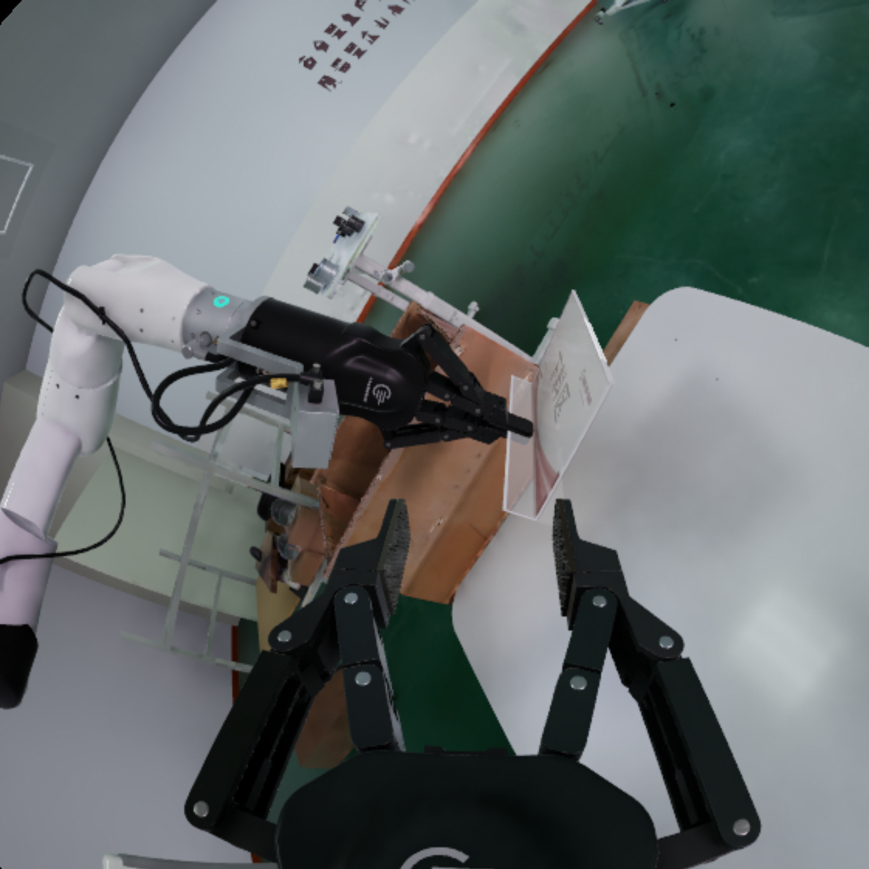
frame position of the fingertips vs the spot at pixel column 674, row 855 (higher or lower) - Higher
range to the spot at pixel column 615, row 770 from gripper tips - 38.4 cm
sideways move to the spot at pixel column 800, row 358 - Right by 31.4 cm
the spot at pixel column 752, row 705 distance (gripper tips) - 32.8 cm
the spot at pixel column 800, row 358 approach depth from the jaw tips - 24.2 cm
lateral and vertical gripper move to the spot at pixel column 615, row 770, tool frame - Right by 12.6 cm, down by 36.2 cm
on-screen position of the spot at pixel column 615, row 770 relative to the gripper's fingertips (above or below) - Below
